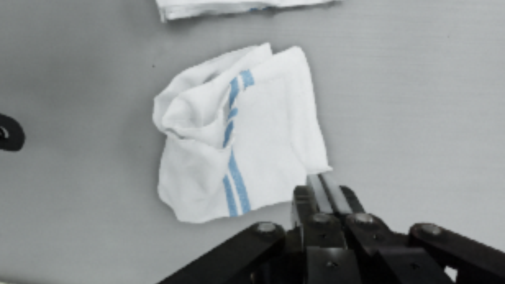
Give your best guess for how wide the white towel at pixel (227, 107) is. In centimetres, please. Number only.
15.5

